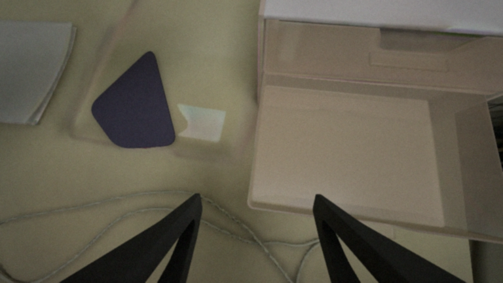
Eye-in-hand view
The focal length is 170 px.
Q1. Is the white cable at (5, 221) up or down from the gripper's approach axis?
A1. down

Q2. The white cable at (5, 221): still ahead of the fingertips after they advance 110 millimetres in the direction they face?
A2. No.

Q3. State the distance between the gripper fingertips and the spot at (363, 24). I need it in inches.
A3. 5.2

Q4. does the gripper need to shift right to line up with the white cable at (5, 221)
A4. No.

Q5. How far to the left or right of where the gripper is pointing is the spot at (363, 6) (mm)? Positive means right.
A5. +69

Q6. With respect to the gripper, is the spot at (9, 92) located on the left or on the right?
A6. left

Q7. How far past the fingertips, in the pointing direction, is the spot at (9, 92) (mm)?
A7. 166

